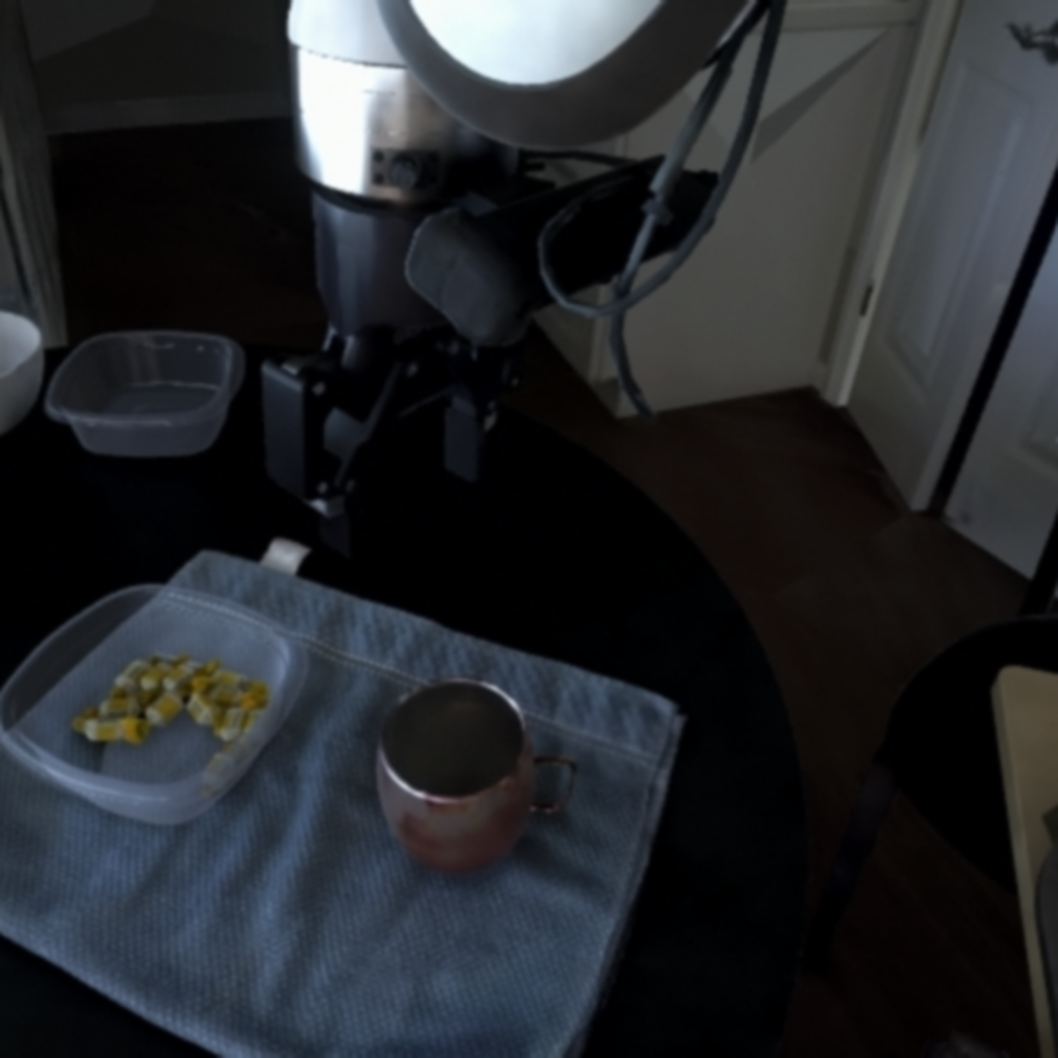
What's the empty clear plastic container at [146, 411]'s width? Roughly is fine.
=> 0.17 meters
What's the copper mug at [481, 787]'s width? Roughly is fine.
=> 0.10 meters
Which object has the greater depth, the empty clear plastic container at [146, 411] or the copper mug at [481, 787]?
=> the empty clear plastic container
